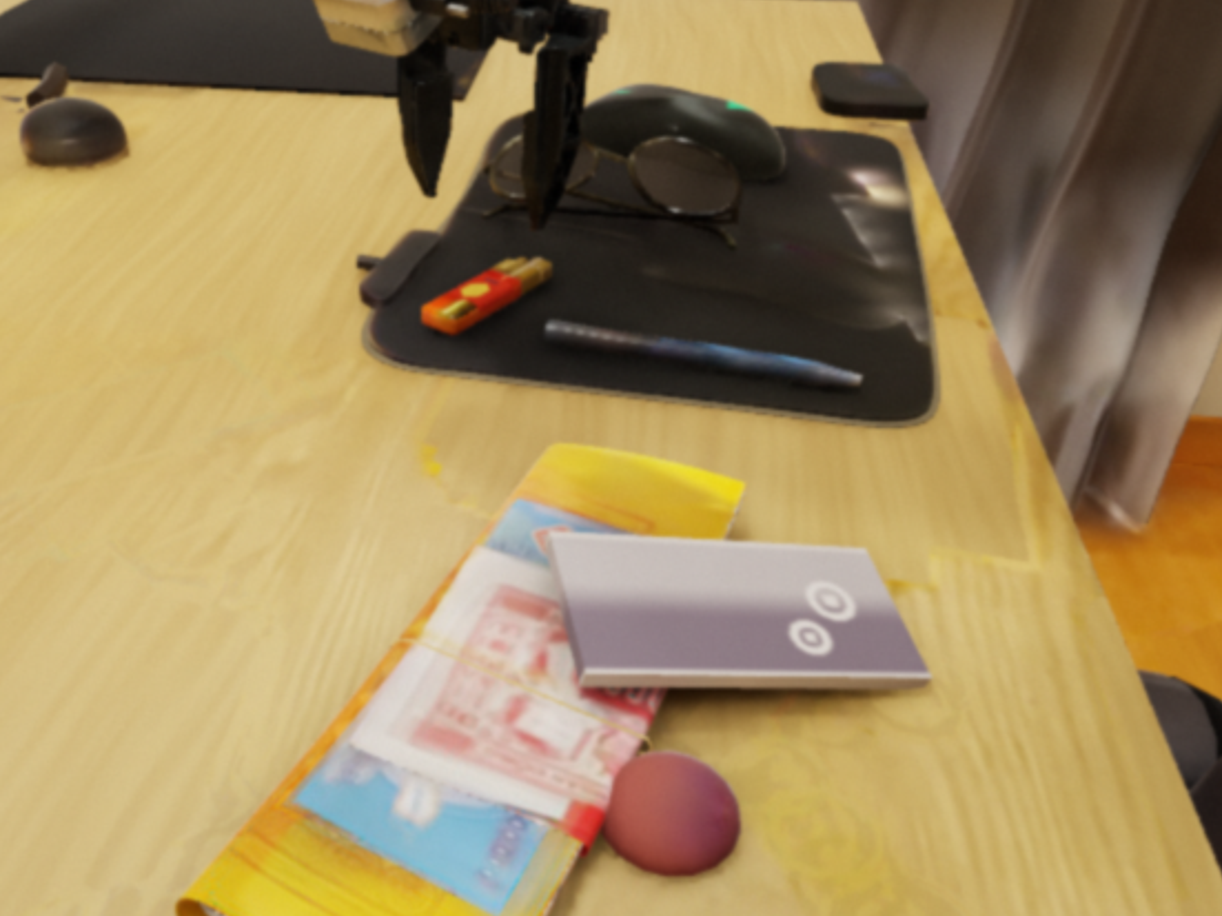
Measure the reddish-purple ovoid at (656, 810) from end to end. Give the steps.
Physical size ≈ 3.5 cm
Edge pixels: (610, 799), (740, 831)
Apparent size = √((740 - 610)² + (831 - 799)²) = 134 px
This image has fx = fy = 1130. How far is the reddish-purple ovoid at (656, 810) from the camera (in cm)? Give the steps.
Distance from the camera = focal length · physical size / apparent size = 1130 · 3.5 / 134 = 29.5 cm
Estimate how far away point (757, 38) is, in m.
0.913
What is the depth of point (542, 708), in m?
0.327
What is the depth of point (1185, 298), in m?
1.560
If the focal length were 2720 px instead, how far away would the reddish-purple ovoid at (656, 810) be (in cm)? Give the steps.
Distance from the camera = focal length · physical size / apparent size = 2720 · 3.5 / 134 = 71.0 cm
